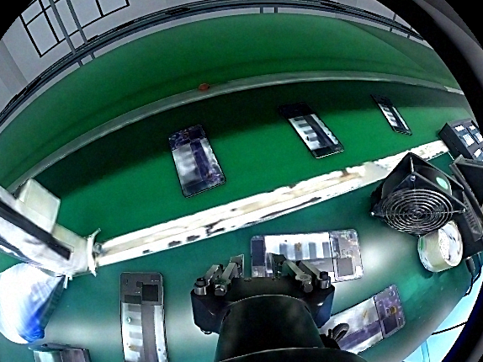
From the TCP, which is closer: the surface at x=251, y=164 or the green conveyor belt located at x=249, y=135? surface at x=251, y=164
From the tips of the fingers, how far is it to the surface at x=232, y=91? Report lengths in m. Just the number. 0.403
From the camera, how far is the surface at x=294, y=102? Report lengths in m. Just the number. 0.417
What's the horizontal offset of the surface at x=294, y=102 from the tool tip in this view? Report lengths in m. Just the number. Count left as positive. -0.101
To get the surface at x=294, y=102 straight ahead of the gripper, up or down in its camera view? up
